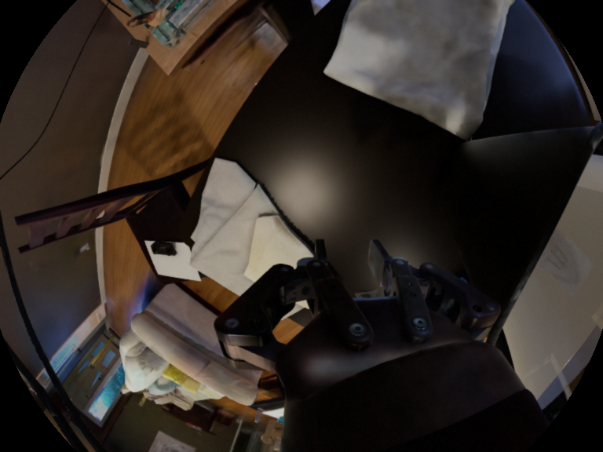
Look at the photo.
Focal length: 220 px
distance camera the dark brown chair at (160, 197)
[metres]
0.76 m or so.
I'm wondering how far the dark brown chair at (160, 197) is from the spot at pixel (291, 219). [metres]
My estimate is 0.68 m.
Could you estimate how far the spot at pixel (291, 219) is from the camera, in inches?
Depth: 15 in.
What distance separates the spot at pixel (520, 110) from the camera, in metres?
I'd say 0.22 m.
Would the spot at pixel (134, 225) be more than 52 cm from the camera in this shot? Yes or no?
yes
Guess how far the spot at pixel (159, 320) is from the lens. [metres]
The camera is 1.28 m from the spot at pixel (159, 320).
